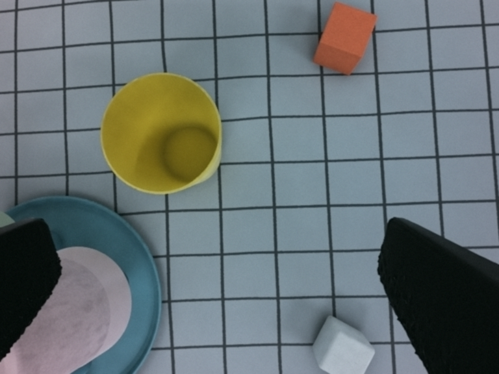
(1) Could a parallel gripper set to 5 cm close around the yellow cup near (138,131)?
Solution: no
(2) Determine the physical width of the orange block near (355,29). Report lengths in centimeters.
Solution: roughly 4 cm
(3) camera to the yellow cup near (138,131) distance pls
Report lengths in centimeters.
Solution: roughly 23 cm
